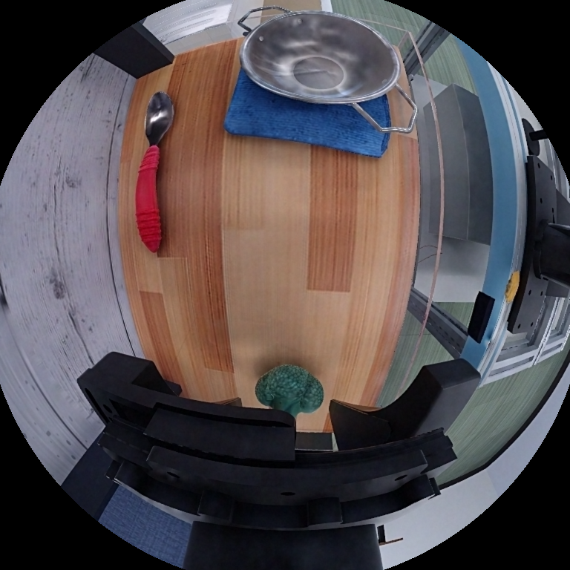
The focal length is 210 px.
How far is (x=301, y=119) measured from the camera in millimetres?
103

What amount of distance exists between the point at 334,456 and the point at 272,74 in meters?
0.18

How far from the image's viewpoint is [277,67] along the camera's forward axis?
8.6cm

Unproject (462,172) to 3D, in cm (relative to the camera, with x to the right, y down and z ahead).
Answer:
(34.1, -21.6, 25.3)

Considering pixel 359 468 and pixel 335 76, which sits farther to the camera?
pixel 335 76

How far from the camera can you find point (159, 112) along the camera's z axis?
4.16 inches

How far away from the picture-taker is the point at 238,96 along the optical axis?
3.92 inches

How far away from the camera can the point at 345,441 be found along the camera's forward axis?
0.10m

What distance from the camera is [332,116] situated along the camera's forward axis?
0.10 meters

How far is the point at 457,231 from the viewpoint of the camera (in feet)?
0.99

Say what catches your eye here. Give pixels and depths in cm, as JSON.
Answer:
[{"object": "green toy broccoli", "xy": [293, 397], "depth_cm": 13.0}, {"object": "spoon", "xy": [144, 216], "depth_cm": 12.1}, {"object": "silver container", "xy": [338, 74], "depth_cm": 8.7}]

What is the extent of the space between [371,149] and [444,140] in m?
0.41

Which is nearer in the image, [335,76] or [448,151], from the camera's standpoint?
[335,76]

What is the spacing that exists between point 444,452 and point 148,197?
0.19 m

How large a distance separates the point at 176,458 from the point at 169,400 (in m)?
0.01

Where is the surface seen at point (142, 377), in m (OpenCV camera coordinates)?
(-0.038, 0.024, 0.042)

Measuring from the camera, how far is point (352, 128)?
0.10 metres
